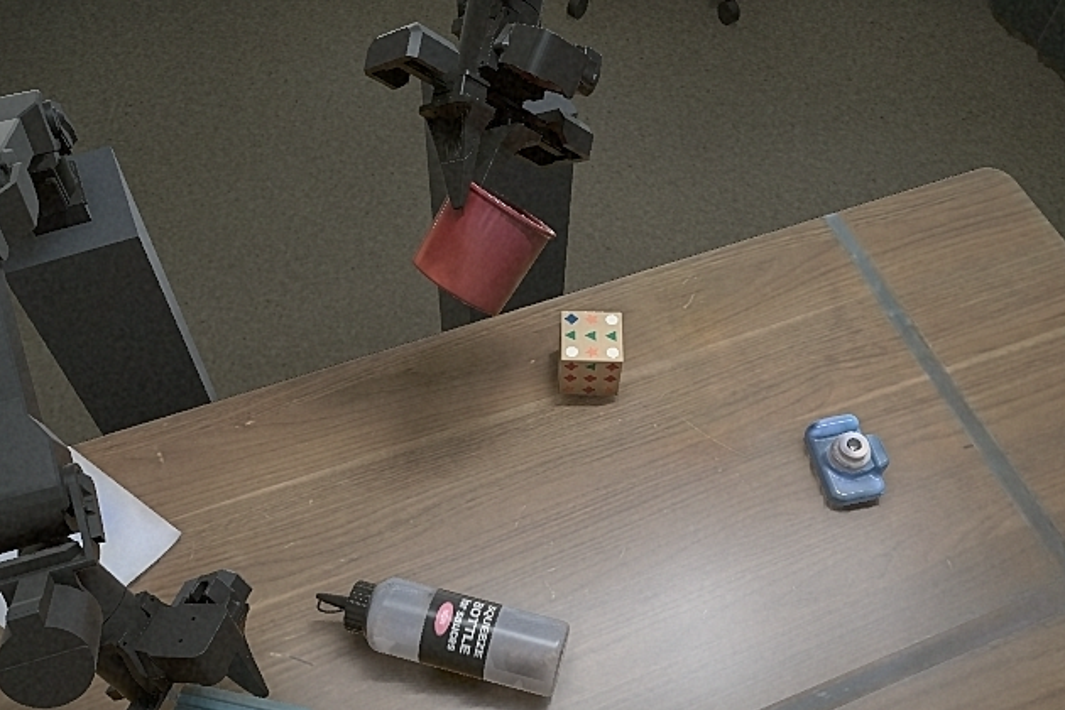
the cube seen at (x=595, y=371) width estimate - 0.058 metres
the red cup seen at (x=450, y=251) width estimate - 0.082 metres
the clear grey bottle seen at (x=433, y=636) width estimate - 0.061 metres
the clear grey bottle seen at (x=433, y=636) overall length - 0.163 metres
